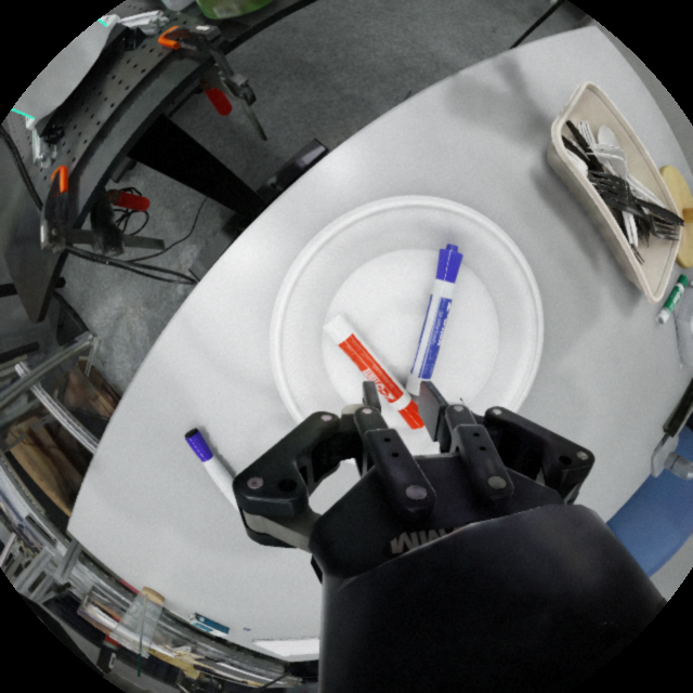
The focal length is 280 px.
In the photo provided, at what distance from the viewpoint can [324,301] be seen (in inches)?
8.39

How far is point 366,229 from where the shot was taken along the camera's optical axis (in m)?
0.187

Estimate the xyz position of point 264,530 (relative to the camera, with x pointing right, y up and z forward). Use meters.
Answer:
(-0.026, -0.059, 0.075)

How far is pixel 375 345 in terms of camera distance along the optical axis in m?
0.227

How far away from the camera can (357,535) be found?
0.062m

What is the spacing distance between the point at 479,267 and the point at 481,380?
100mm

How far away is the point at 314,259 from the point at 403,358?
107 millimetres

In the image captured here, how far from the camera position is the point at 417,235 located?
19.7 cm

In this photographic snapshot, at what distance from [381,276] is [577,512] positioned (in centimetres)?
20.0

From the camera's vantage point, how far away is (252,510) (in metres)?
0.073

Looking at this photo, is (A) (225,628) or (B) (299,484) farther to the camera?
(A) (225,628)

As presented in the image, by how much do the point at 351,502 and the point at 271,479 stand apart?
26mm

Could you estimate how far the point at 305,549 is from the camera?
6.9 centimetres

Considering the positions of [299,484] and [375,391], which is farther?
[375,391]

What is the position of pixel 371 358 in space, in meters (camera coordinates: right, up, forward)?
(0.019, -0.009, 0.213)

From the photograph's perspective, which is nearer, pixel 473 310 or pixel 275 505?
pixel 275 505

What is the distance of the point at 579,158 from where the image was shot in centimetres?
16.5

